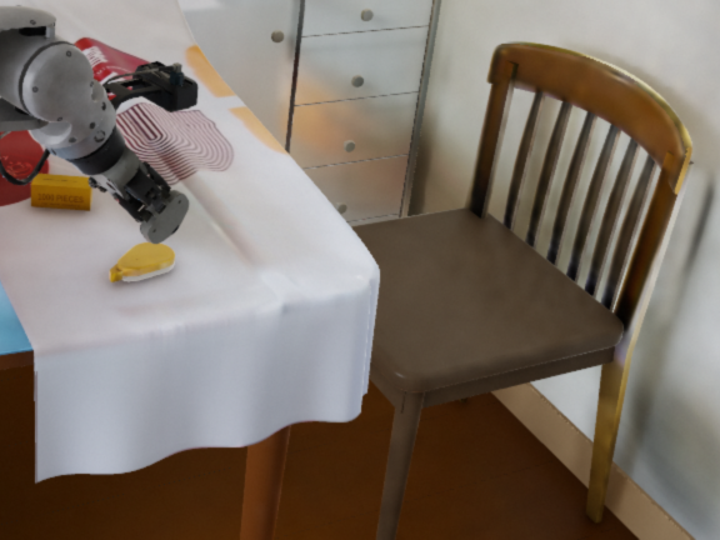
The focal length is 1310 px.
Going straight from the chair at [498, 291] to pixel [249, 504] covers 0.6 m.
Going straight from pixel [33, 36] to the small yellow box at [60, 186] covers 0.4 m.
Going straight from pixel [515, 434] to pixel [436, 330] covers 0.6 m.
